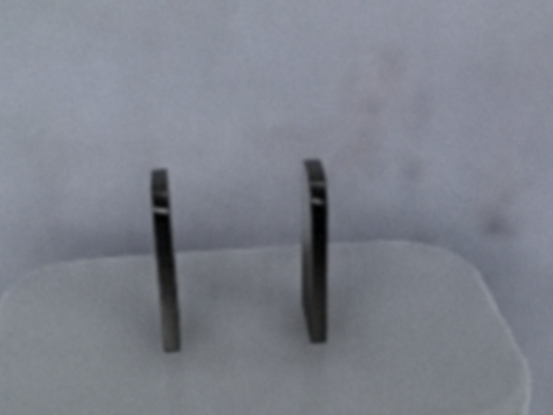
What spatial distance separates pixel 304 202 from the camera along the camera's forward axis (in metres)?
0.084

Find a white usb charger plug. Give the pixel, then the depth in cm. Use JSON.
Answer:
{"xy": [183, 386], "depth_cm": 8.2}

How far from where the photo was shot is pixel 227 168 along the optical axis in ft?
0.392

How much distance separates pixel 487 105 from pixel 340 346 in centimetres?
4.6

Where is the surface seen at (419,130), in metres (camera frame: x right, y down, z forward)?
(0.017, -0.009, 0.120)

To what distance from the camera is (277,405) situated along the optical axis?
80 mm

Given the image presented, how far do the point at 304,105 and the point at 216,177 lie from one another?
0.56 inches

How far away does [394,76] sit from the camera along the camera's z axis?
0.381 ft

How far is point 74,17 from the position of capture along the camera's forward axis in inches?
4.23

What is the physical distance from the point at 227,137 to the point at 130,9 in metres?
0.020

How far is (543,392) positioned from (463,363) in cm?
6.4

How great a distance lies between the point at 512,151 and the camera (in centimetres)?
12.3

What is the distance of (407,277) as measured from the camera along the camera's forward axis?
96mm

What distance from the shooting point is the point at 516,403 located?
0.081 metres

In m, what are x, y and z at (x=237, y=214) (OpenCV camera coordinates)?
(-0.005, 0.001, 0.123)
